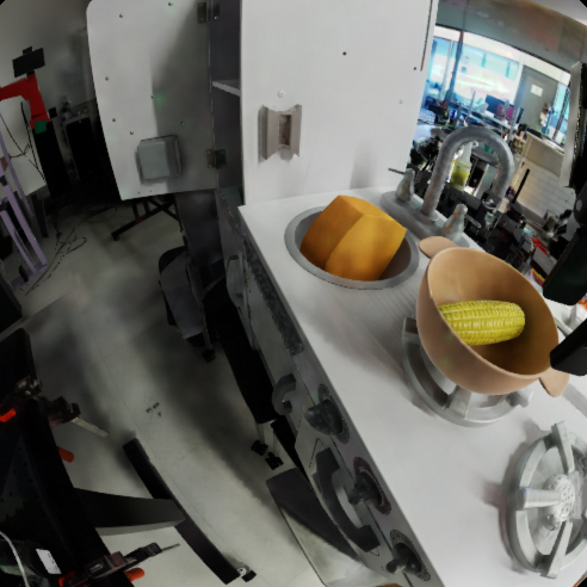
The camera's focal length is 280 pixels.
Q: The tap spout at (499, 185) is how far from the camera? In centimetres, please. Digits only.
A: 26.7
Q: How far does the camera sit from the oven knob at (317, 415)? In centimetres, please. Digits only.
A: 22.9
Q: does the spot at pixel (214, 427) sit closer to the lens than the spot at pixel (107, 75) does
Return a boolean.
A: false
